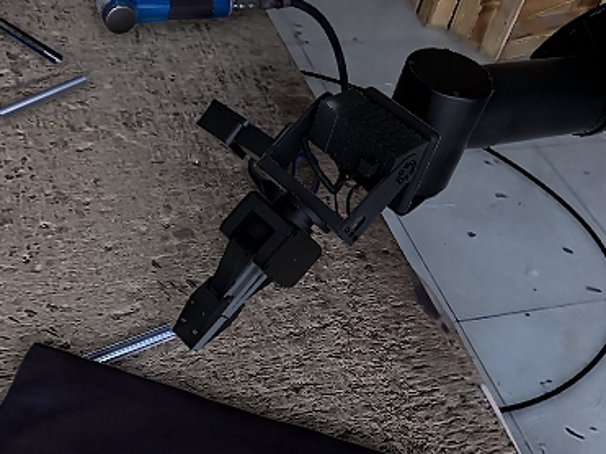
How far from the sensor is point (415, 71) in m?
0.668

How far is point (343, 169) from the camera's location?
2.182ft

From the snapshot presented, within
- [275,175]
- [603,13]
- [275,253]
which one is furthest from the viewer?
[603,13]

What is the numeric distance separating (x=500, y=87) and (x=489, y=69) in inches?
0.92

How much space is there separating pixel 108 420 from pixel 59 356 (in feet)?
0.237

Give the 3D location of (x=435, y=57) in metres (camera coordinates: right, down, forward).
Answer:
(0.113, -0.146, 0.693)

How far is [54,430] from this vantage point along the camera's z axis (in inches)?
23.79

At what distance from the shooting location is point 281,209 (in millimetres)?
638

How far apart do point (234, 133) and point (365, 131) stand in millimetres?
116

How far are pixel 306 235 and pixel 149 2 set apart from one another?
1.804 feet

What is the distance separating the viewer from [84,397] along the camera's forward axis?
0.631m

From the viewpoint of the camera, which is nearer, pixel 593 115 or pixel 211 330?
pixel 211 330

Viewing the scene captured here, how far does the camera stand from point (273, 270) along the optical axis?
2.057 feet

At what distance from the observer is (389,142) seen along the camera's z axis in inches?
24.59

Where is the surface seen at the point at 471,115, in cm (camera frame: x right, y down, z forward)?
(14.0, -9.3, 67.2)

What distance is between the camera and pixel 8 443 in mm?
589

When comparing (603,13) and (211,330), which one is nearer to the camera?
(211,330)
